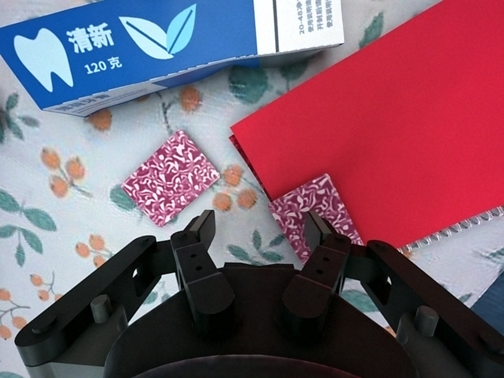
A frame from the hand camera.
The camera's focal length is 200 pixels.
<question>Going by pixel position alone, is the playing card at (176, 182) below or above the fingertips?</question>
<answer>above</answer>
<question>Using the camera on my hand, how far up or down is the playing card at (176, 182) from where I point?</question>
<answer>up: 21 mm</answer>
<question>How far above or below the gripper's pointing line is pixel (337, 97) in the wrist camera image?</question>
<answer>up: 92 mm</answer>
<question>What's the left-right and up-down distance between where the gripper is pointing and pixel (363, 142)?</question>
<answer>right: 82 mm, up: 60 mm</answer>
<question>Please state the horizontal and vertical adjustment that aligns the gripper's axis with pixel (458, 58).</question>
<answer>right: 137 mm, up: 117 mm</answer>
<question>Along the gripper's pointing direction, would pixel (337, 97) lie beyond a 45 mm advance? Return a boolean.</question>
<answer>false</answer>
